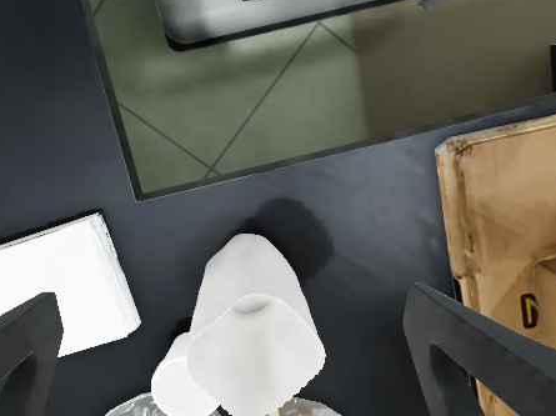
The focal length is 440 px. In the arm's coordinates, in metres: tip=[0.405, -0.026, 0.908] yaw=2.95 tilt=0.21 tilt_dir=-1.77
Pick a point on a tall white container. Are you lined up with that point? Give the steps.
Tall white container: at (246, 314)
Where the gripper would land: (231, 104)
Offset right in the image ≈ 0.009 m
Offset up in the image ≈ -0.129 m
Image right, in the arm's axes = (cos(yaw), sin(yaw)) = (cos(2.95), sin(2.95)) = (-0.982, 0.190)
Image up, in the arm's axes = (-sin(yaw), cos(yaw)) = (-0.190, -0.982)
Move = offset right · image right + offset up · image up = 0.009 · (-0.982, 0.190) + (-0.129) · (-0.190, -0.982) = (0.016, 0.128) m
Goal = tip + move = (0.405, -0.026) + (0.016, 0.128) = (0.421, 0.102) m
Length of the move = √(0.016² + 0.128²) = 0.129 m
Lined up (within 0.02 m)? 0.129 ≥ 0.02, so no
